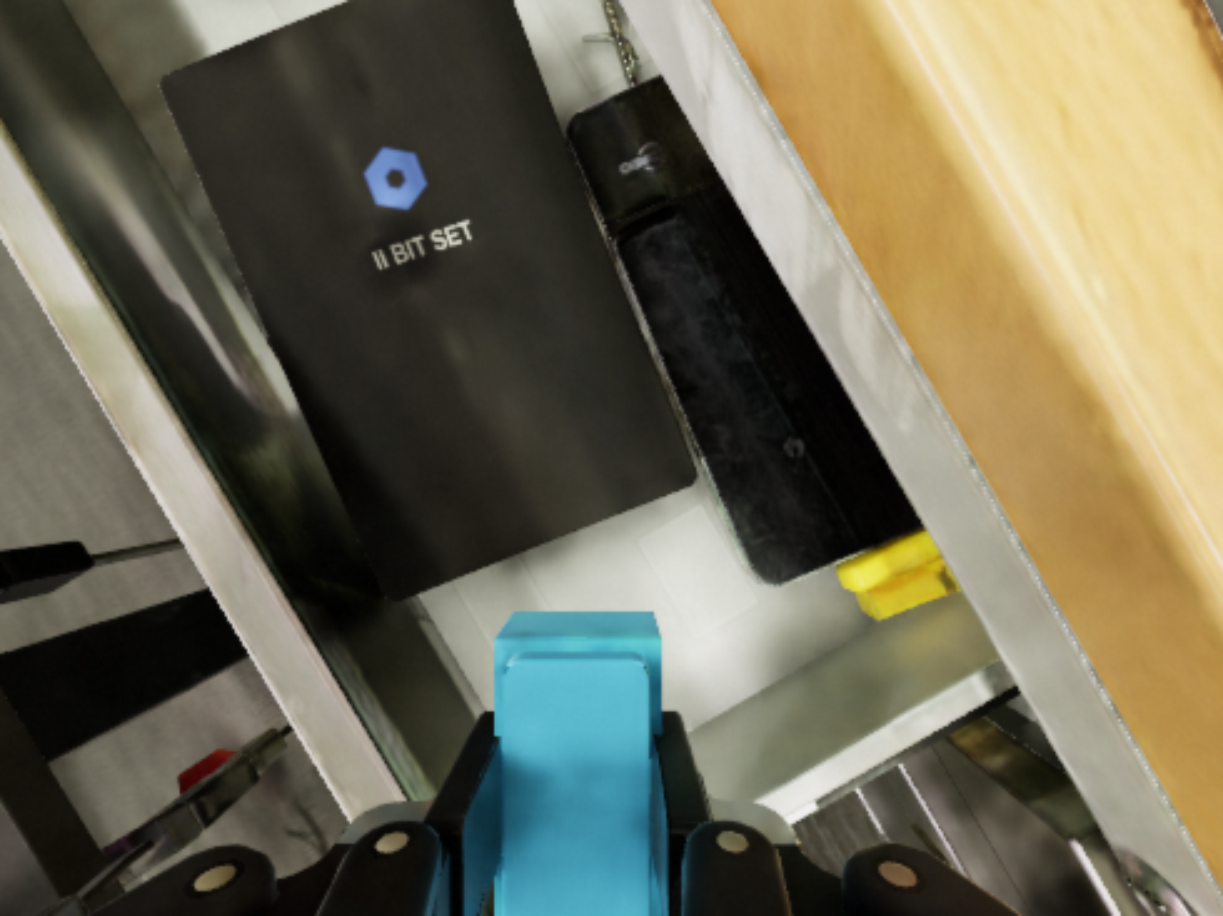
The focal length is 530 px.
The estimate for the length of the black flat case near (425, 240) is 20 cm.
To fit around the black flat case near (425, 240), the fingers should spread 12 cm.
The direct distance between the black flat case near (425, 240) and the blue block near (590, 872) works out to 19 cm.
The distance between the lens and the blue block near (590, 872) is 10 cm.
The distance from the camera to the black flat case near (425, 240) is 19 cm.
